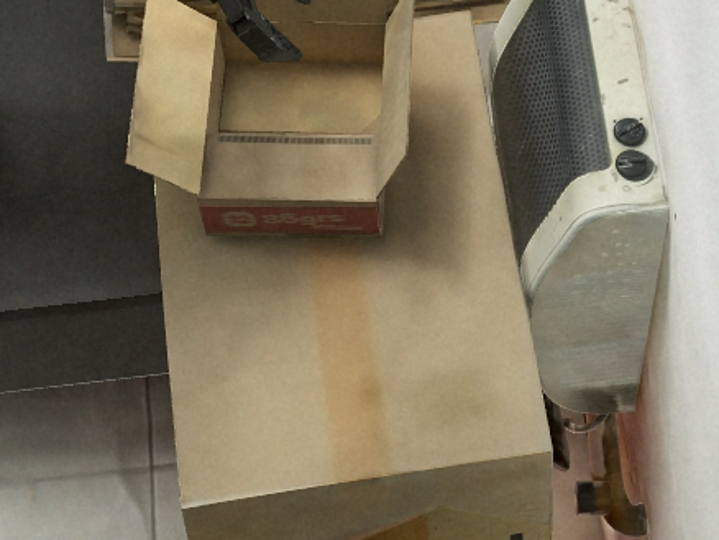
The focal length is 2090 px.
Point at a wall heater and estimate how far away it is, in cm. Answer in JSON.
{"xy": [568, 235], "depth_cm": 221.6}
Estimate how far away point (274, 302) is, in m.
2.32
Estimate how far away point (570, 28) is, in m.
2.30
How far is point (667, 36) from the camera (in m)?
2.09
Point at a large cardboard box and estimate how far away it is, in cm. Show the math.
Position in the image: (312, 353)
Edge pixels: (165, 341), (521, 277)
Size in the image = sqrt((521 - 165)**2 + (341 - 277)**2) = 362 px
Actual size ~ 39.9 cm
Depth = focal length * actual size / size in the image = 2090 * 39.9 / 362 = 230.4 cm
